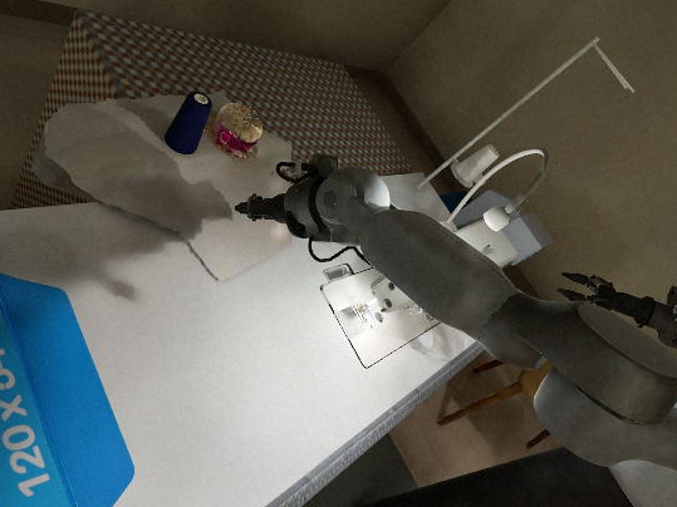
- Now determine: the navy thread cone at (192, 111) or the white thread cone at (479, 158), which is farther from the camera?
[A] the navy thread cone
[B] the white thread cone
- [B]
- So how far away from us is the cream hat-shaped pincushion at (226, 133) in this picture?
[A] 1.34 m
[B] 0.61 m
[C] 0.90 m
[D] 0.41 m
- [C]
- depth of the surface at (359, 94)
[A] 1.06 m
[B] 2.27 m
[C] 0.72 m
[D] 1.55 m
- [D]
